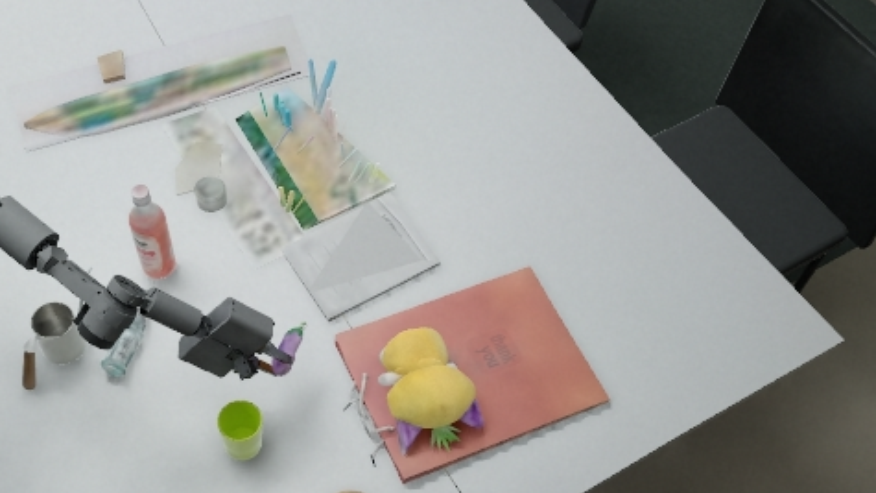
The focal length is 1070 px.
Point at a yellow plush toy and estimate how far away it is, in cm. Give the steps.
Location: (421, 392)
Opposite edges: (409, 329), (446, 448)
Apparent size = √((446 - 409)² + (448 - 329)²) = 125 px
Real size ≈ 20.6 cm
Distance from the camera = focal length · real size / apparent size = 1070 · 20.6 / 125 = 176.3 cm
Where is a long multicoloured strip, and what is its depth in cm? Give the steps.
Location: (47, 100)
Opposite edges: (17, 119), (302, 46)
Apparent size = √((302 - 17)² + (119 - 46)²) = 294 px
Real size ≈ 60.1 cm
Distance from the camera = focal length · real size / apparent size = 1070 · 60.1 / 294 = 218.7 cm
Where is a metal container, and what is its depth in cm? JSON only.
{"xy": [58, 342], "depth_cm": 179.7}
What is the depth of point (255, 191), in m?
2.060
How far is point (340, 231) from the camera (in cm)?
201.1
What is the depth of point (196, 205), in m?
2.041
